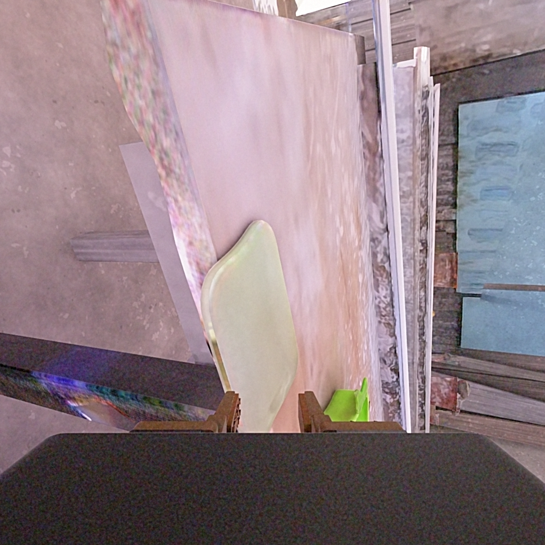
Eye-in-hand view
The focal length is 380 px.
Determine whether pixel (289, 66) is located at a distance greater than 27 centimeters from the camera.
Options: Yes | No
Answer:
Yes
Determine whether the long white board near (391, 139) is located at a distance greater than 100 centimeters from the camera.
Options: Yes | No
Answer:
No
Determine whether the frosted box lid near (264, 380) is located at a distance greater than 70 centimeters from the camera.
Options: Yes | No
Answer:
No
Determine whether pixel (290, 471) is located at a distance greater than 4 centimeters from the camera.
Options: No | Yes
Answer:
Yes
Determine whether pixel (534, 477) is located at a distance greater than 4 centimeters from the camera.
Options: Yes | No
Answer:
Yes
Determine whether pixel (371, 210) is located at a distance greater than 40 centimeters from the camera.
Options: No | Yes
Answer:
Yes
